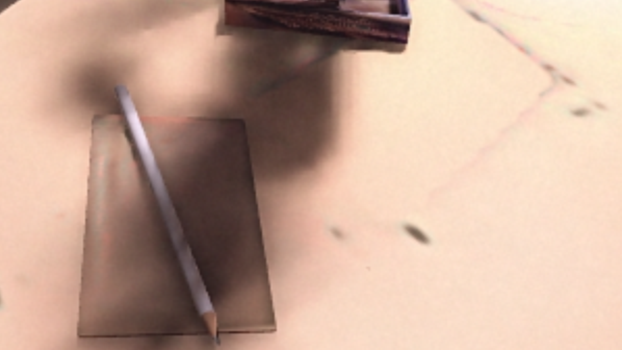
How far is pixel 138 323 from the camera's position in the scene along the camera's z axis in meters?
0.47

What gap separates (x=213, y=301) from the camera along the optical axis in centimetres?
47.6

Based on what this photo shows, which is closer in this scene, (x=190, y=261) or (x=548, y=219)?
(x=190, y=261)

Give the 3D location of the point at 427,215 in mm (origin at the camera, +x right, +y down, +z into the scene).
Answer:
(61, 21, 520)

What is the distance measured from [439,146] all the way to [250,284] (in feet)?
0.46

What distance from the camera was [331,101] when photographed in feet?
1.87

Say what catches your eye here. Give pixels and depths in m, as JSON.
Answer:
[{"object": "thin pinkish rectangular sheet", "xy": [132, 269], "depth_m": 0.485}, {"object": "white writing utensil", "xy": [154, 184], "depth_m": 0.511}]

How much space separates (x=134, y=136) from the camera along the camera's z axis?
533mm

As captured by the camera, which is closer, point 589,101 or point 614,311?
point 614,311

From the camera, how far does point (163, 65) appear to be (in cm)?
58.2

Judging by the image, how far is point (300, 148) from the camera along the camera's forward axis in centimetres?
54.6

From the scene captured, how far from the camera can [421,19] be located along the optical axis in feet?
2.04

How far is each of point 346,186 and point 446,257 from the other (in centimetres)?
6.7

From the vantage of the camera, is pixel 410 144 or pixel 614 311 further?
pixel 410 144

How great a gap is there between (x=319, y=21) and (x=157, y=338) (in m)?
0.23

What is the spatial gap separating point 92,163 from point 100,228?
43 millimetres

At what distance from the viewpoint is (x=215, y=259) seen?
49.2 centimetres

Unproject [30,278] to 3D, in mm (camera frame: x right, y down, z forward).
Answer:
(-134, 49, 482)
